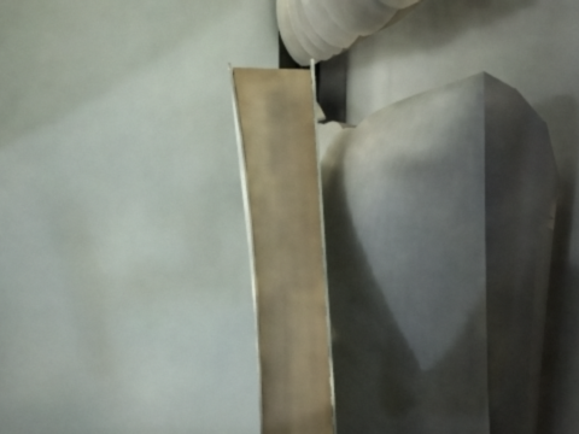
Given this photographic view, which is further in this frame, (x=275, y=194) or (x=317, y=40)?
(x=317, y=40)

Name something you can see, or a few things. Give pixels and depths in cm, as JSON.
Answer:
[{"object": "rectangular slab", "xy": [278, 112], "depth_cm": 17.9}]

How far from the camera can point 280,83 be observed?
185 millimetres

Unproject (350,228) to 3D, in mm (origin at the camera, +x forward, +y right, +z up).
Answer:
(169, 18, -3)

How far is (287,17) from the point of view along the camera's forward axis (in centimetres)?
47.5

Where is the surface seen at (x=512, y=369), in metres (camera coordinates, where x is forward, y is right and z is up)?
(0.153, 0.060, -0.041)

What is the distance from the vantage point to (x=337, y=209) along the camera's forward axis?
6.92 inches

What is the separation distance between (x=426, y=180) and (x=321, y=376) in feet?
0.187

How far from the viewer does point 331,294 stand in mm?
187

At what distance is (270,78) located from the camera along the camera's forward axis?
0.186 m

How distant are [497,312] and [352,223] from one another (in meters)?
0.047

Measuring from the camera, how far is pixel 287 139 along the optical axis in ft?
0.570

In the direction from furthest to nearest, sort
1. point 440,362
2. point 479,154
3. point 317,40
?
1. point 317,40
2. point 440,362
3. point 479,154

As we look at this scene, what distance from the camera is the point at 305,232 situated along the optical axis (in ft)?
0.520

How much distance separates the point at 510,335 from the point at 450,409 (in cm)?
2.7

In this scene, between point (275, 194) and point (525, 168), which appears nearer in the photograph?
point (525, 168)

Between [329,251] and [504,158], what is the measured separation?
64 millimetres

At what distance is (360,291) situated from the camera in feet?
0.560
